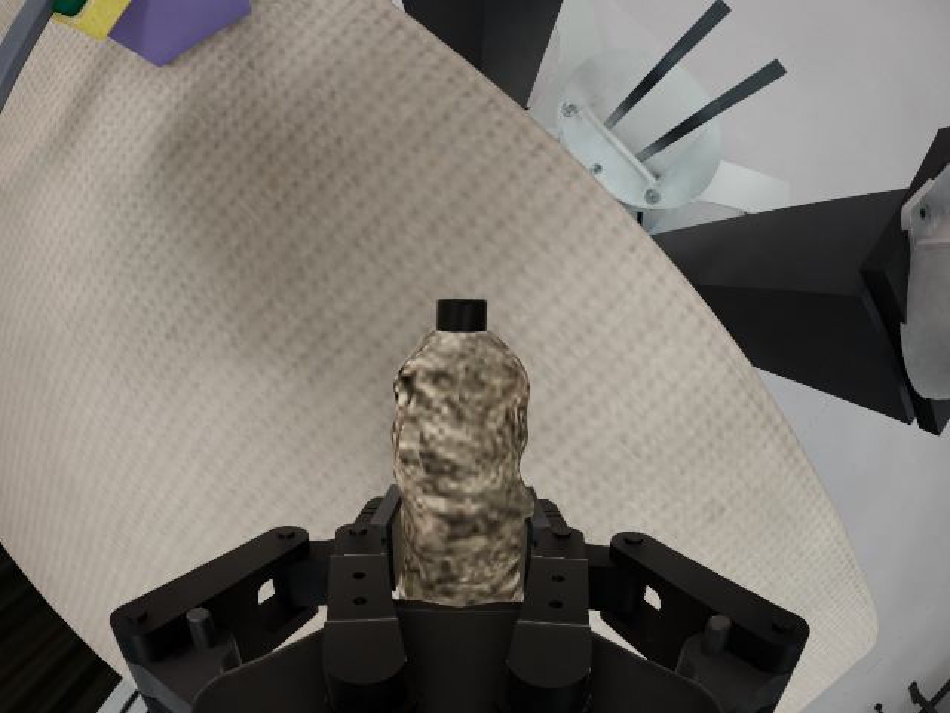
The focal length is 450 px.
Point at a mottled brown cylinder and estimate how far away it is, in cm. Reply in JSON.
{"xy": [468, 431], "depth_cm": 10.9}
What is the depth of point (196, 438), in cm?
22.9
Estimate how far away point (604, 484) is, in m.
0.236
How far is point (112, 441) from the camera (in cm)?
23.0
